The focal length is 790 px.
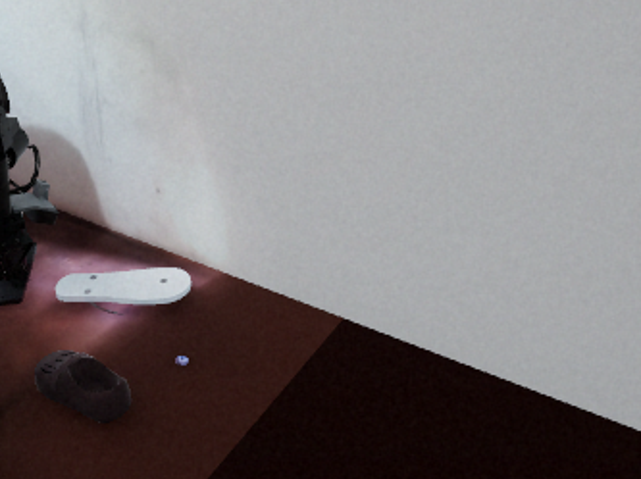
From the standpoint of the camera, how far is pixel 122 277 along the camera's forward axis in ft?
4.86

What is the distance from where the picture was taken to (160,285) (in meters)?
1.46

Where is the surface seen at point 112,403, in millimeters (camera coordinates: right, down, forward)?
(-316, 242, 1202)

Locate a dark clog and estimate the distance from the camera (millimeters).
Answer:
(66, 368), 1232 millimeters

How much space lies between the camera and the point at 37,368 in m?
1.26

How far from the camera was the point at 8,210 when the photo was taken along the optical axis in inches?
49.31

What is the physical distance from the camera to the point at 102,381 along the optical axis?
4.142ft

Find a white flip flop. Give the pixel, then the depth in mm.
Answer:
(160, 289), 1451 mm

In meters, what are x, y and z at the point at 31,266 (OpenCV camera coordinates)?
(-0.573, 0.051, 1.556)

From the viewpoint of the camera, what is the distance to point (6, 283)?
1.50m

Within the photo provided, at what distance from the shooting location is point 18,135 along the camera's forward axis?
4.161 feet

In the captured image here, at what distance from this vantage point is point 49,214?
1.30 m
